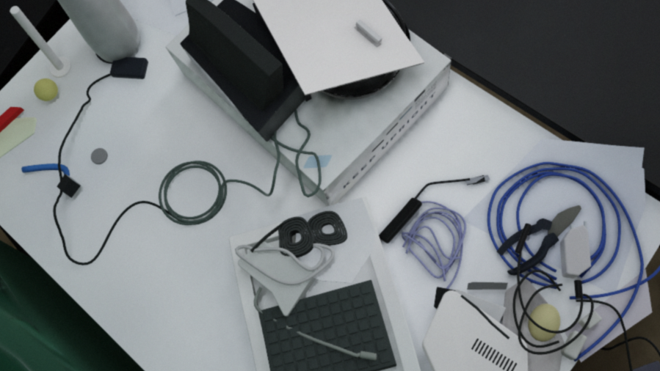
How far does the white cardboard box at pixel (345, 161) lie from the point of view of this shot? In centimeters, please. About 112.7 centimeters.
What's the distance from my viewpoint to point (603, 232)? In centimeters, please. Approximately 115.5 centimeters.
What's the camera's distance to point (458, 127)? In centimeters, please. Maybe 124.7 centimeters.
